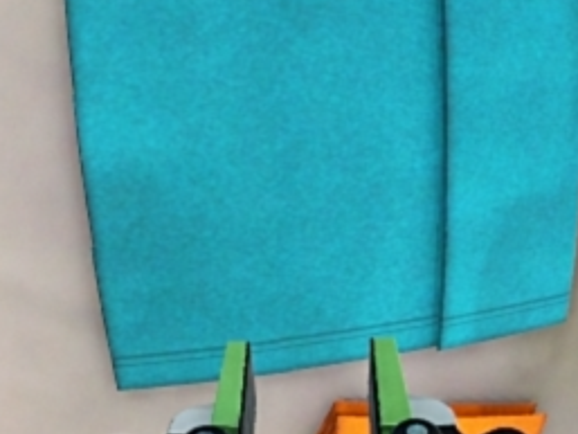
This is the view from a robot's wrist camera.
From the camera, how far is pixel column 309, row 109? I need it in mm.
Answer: 225 mm
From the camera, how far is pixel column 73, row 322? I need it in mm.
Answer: 233 mm
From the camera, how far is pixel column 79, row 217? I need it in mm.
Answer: 222 mm
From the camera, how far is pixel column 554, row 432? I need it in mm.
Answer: 314 mm
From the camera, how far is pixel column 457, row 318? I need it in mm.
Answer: 261 mm
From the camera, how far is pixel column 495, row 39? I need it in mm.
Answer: 228 mm
